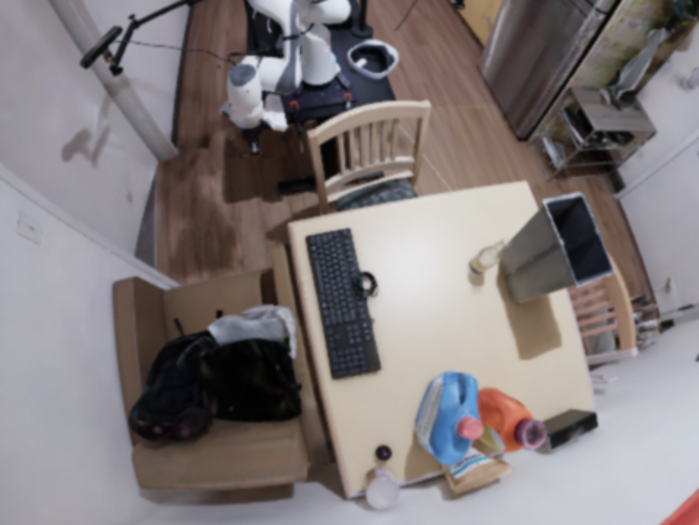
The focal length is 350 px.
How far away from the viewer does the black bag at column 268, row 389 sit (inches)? 37.2 inches
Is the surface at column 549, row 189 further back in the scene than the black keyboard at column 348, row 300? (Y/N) Y
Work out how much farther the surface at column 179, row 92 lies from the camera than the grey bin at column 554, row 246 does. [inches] 57.7 inches
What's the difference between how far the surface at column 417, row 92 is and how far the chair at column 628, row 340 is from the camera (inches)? 53.1 inches
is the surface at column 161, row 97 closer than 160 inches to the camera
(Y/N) Y
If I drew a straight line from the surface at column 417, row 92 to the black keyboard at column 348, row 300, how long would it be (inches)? 74.2 inches
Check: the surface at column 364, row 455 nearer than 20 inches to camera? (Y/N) N
